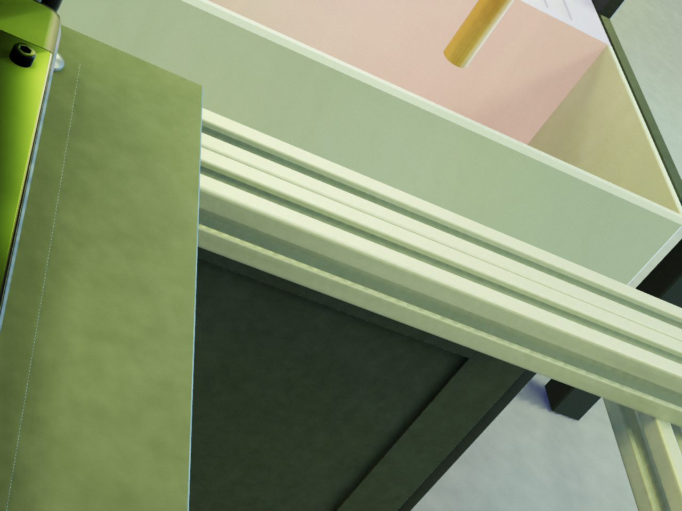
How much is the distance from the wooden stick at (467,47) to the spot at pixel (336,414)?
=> 229 mm.
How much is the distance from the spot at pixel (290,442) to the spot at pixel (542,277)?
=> 394 mm.
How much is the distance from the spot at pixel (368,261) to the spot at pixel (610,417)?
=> 130 mm.
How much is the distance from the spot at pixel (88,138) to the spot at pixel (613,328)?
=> 189 mm.
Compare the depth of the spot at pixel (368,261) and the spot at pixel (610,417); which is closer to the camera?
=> The spot at pixel (368,261).
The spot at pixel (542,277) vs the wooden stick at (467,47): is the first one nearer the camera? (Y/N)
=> Y.
